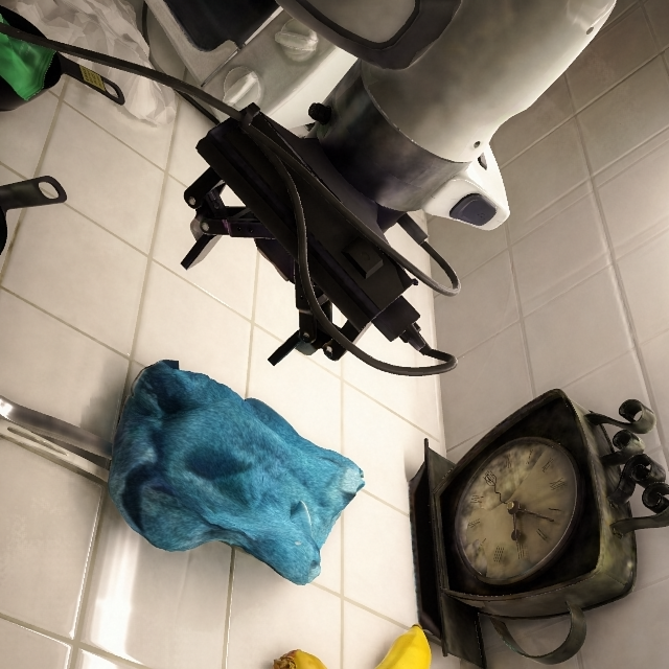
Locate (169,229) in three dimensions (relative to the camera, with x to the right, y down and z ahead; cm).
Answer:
(-14.2, -9.1, 85.0)

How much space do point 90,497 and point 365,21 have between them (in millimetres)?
356

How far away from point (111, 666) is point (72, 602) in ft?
0.148

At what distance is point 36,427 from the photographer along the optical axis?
0.635 m

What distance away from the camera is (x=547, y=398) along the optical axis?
84.8cm

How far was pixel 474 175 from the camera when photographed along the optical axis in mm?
576

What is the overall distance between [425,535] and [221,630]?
25.7 centimetres

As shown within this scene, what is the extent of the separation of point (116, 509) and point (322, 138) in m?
0.286

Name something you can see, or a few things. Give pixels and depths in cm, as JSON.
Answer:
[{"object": "utensil", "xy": [17, 414], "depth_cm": 63.0}, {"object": "blue cloth", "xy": [222, 455], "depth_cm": 69.0}]

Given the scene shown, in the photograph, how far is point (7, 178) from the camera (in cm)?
73.8

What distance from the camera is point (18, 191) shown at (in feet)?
2.217

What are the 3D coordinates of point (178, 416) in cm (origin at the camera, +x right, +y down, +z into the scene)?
(-11.0, 5.8, 69.0)

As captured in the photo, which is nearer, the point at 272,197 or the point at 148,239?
the point at 272,197

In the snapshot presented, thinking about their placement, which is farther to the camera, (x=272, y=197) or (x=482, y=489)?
(x=482, y=489)

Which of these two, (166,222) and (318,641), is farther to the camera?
(166,222)

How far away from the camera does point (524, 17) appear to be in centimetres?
47.2

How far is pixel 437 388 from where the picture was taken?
1047 mm

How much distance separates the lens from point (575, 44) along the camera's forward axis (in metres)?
0.489
